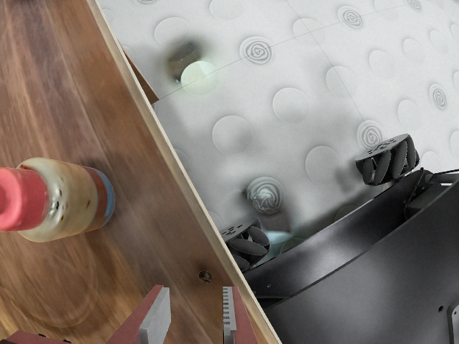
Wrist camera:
How much lateral travel brings the tool tip in line with point (355, 326)?
Answer: Right 7.9 inches.
What lateral offset separates point (331, 339) from the gripper's fingertips?
Answer: Right 6.5 inches.
What forward advance puts the fingertips level with point (331, 339)?
Answer: Approximately 7.6 inches.
What distance along the pointing axis separates the jaws from point (355, 326)?
Answer: Approximately 7.6 inches.
